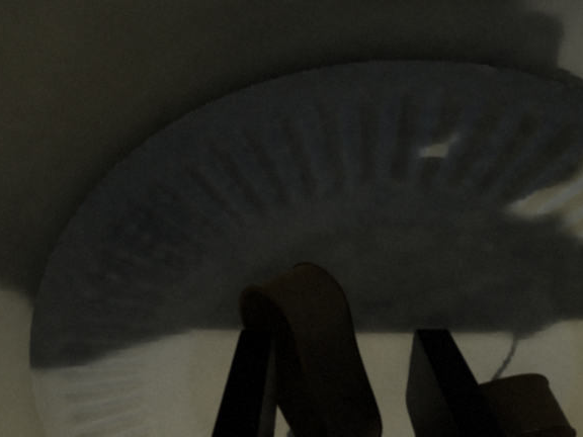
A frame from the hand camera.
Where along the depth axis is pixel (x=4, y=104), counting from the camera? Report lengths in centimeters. Roughly 9.7 centimeters from the viewpoint.
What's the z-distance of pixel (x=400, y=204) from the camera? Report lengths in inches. 3.8 inches, roughly.
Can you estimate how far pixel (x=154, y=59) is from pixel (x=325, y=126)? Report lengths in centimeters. It comes to 4.8 centimeters.
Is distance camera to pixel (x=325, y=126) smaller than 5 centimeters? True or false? False
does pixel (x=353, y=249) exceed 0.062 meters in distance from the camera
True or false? True
